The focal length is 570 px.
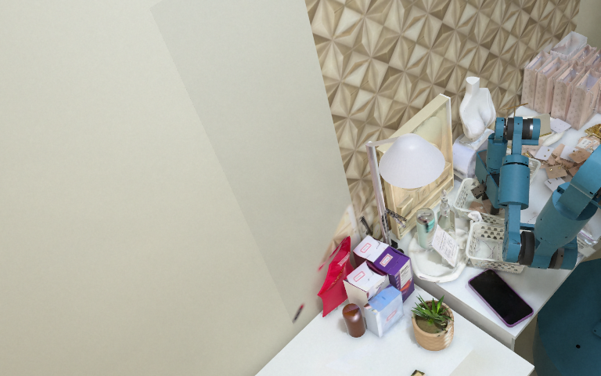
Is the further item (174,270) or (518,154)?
(518,154)

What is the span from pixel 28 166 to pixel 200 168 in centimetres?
31.6

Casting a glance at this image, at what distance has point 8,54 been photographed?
762 mm

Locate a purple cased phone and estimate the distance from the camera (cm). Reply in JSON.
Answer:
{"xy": [518, 310], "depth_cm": 141.4}

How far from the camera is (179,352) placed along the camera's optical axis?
4.215 ft

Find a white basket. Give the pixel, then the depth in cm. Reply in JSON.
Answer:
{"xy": [484, 249], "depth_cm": 156.2}

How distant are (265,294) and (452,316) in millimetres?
473

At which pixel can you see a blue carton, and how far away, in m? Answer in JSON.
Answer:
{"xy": [376, 312], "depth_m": 1.456}

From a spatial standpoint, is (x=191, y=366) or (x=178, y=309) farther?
(x=191, y=366)

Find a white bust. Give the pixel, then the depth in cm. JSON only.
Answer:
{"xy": [482, 110], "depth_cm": 159.1}

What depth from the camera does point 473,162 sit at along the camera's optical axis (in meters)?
1.777

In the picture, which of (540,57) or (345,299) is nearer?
(345,299)

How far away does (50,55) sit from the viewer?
799 mm

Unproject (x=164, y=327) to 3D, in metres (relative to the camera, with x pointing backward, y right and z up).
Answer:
(-1.213, -0.288, -0.295)

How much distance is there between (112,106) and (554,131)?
55.50 inches

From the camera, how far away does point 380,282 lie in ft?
4.867

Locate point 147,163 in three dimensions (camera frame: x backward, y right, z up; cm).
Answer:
(-99.4, -26.6, 4.3)

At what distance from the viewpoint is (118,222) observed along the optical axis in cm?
100.8

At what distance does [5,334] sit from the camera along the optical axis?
954 millimetres

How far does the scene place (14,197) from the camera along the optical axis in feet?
2.810

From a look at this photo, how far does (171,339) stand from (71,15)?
728 millimetres

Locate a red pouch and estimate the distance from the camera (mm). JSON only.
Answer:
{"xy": [328, 291], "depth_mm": 1532}
